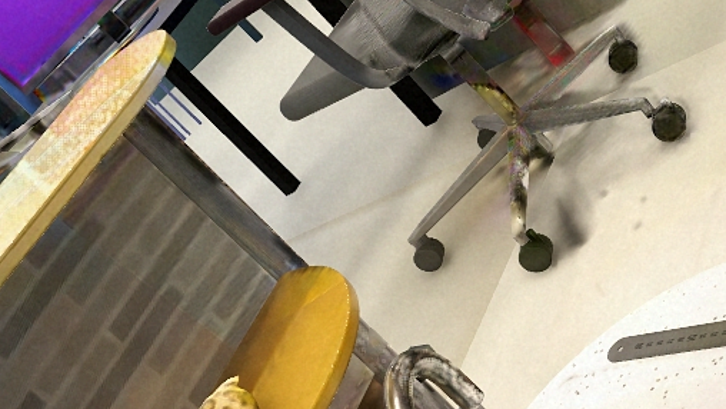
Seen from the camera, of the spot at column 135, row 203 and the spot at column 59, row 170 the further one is the spot at column 135, row 203.
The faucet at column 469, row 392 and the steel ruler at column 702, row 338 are 20 cm apart.
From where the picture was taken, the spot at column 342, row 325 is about 70 cm away.
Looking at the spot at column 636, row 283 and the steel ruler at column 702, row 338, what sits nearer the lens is the steel ruler at column 702, row 338.
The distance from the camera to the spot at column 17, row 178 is 72 cm.
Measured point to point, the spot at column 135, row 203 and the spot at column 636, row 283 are 147 cm apart.
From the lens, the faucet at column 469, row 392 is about 79 cm away.
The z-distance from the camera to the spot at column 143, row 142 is 79 cm.
